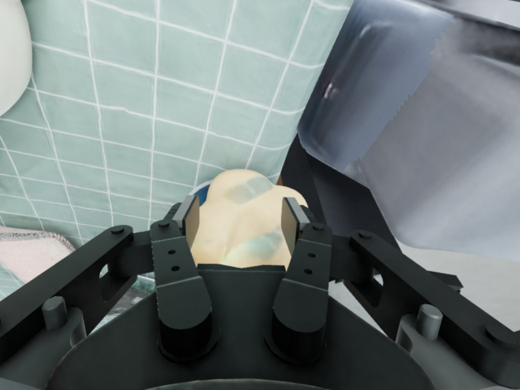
I want to know the distance between the gripper fingertips and the surface at 467,99. Tell me briefly.
Distance is 27.0cm.
How far do the arm's fingertips sit from the surface at 445,161? Tell me briefly.
Estimated at 24.7cm.
